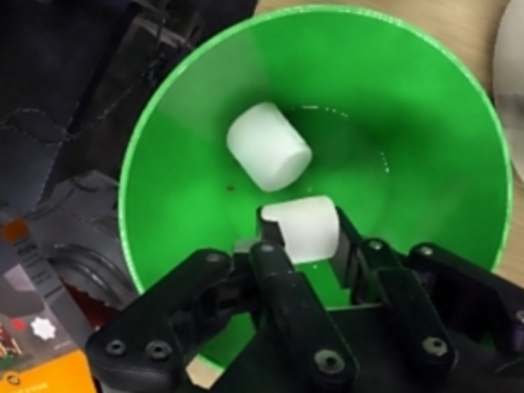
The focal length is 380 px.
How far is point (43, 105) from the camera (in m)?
0.22
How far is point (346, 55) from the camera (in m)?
0.15
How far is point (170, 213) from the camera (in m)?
0.17
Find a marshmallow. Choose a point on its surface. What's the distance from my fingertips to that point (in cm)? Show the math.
Where the fingertips would meet: at (297, 225), depth ≈ 17.2 cm
Marshmallow: at (315, 239), depth ≈ 14.8 cm
Ahead = object depth - fingertip depth = 14.8 - 17.2 = -2.4 cm
Right of the fingertips ≈ 0.4 cm
Down from the fingertips ≈ 0.3 cm
Total distance = √(ahead² + right² + down²) = √((-2.4)² + 0.4² + 0.3²) = 2.5 cm
